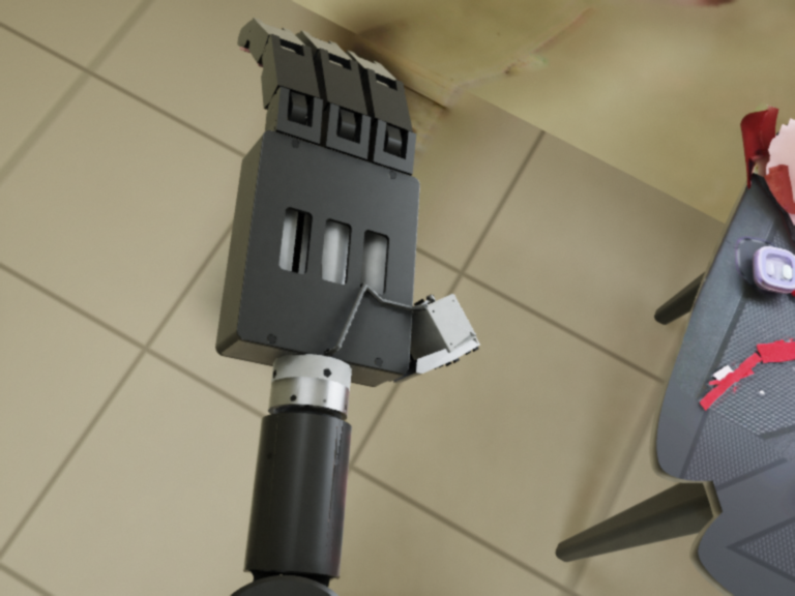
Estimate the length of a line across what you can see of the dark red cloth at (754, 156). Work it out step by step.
True size ≈ 11.3 cm
Edge pixels: (750, 188), (761, 102)
Size in the image = √((761 - 750)² + (188 - 102)²) = 87 px
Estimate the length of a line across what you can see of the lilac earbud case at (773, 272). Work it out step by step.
True size ≈ 5.5 cm
Edge pixels: (773, 247), (773, 291)
Size in the image = 291 - 247 = 44 px
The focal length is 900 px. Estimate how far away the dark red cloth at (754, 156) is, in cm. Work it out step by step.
Depth = focal length · true size / size in the image = 900 · 11.3 / 87 = 116.9 cm
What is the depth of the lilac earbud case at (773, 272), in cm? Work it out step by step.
Depth = focal length · true size / size in the image = 900 · 5.5 / 44 = 112.5 cm
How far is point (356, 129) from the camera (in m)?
0.57
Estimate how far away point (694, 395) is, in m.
1.06
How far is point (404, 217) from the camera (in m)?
0.56
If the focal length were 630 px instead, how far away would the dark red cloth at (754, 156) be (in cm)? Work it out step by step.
Depth = focal length · true size / size in the image = 630 · 11.3 / 87 = 81.8 cm
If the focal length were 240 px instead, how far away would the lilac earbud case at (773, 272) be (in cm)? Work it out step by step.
Depth = focal length · true size / size in the image = 240 · 5.5 / 44 = 30.0 cm
